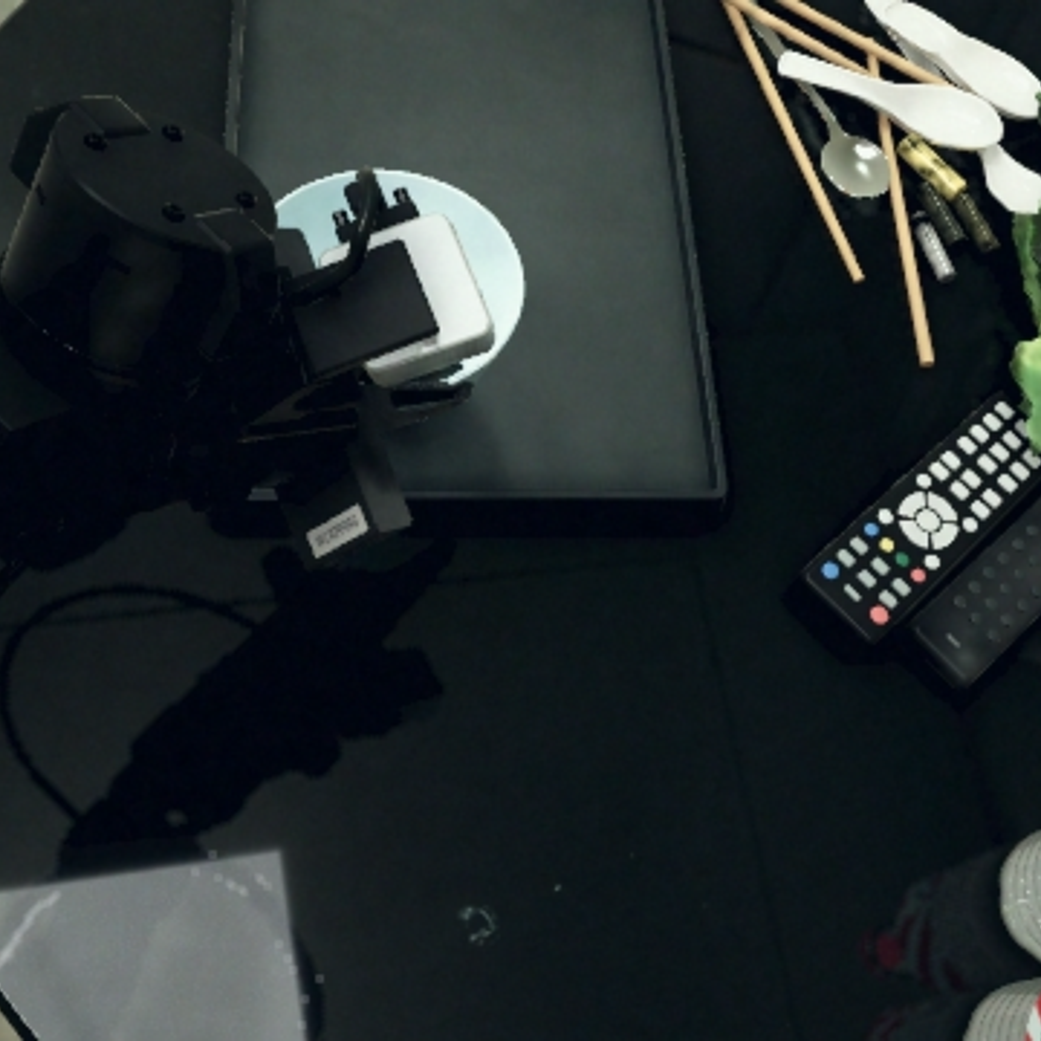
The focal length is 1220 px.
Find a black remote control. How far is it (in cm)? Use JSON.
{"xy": [938, 490], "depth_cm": 60.3}
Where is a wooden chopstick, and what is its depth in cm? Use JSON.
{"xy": [918, 322], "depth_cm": 66.2}
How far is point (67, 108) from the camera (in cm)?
30.7
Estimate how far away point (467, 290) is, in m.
0.37
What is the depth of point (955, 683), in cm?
57.0
